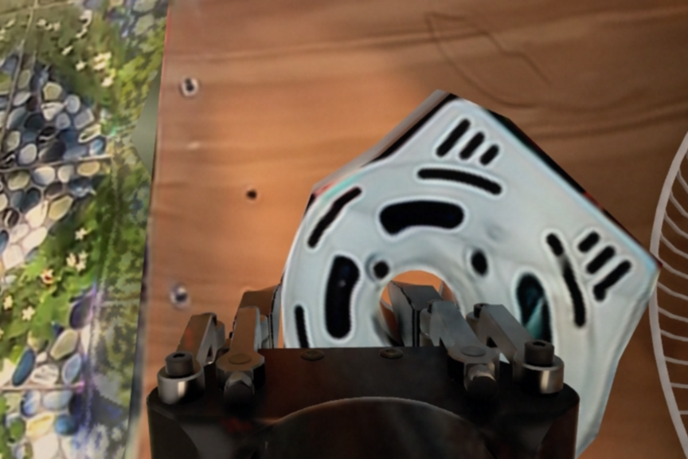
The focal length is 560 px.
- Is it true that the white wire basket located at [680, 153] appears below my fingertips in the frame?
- No.
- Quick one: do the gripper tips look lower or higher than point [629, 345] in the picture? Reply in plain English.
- In the picture, the gripper tips appear higher than point [629, 345].
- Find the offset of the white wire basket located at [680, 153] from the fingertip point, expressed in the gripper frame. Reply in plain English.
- 14.6 centimetres to the right, 5.6 centimetres up and 1.4 centimetres forward.
